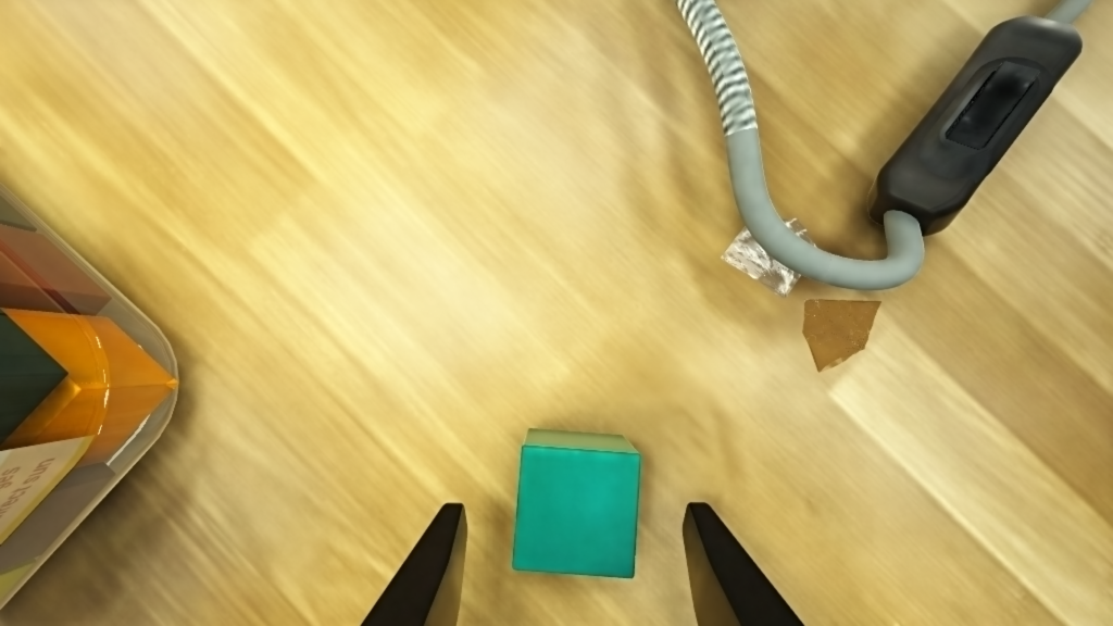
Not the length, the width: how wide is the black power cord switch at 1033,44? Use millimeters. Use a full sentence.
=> Side to side, the width of the black power cord switch at 1033,44 is about 21 millimeters.
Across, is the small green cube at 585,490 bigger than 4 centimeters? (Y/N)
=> N
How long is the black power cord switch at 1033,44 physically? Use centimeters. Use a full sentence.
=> A ruler laid along the black power cord switch at 1033,44 would read about 6.2 centimeters.
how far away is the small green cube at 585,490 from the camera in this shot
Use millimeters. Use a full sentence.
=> Along the camera's viewing axis, the small green cube at 585,490 is 100 millimeters out.
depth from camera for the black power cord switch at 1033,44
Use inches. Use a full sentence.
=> In this image, the depth of the black power cord switch at 1033,44 is roughly 4.6 inches.
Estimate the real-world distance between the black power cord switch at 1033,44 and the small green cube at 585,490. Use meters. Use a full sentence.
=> Taking depth into account, the black power cord switch at 1033,44 and the small green cube at 585,490 are 0.152 meters apart.
